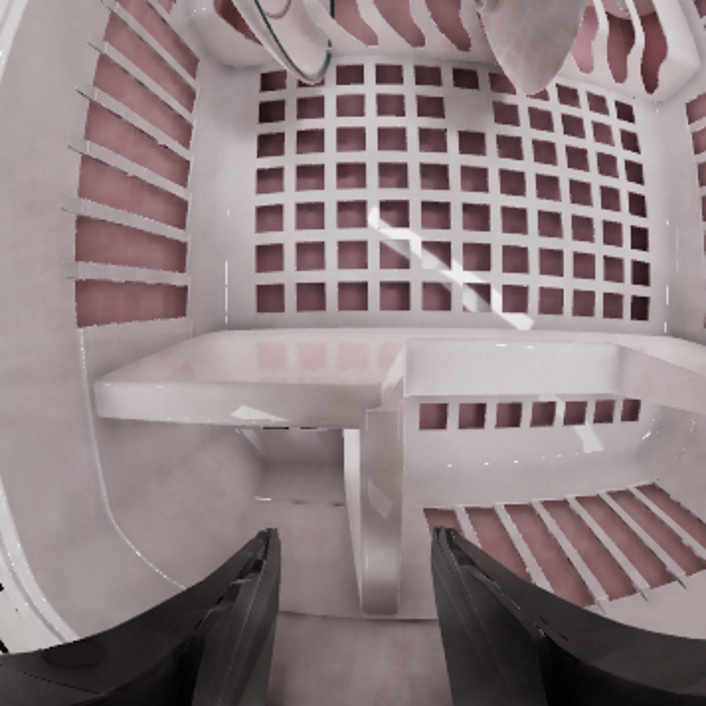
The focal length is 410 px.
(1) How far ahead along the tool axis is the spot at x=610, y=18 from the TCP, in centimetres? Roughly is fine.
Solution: 22 centimetres along the approach axis.
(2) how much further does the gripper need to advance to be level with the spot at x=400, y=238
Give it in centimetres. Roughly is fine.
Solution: Around 13 centimetres to go.
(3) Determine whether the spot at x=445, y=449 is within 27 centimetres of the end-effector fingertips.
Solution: Yes
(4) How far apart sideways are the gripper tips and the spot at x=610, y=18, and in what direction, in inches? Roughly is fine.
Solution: Maybe 7 inches to the right.
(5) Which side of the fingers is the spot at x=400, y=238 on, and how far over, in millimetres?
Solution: For the spot at x=400, y=238: 20 millimetres to the right.
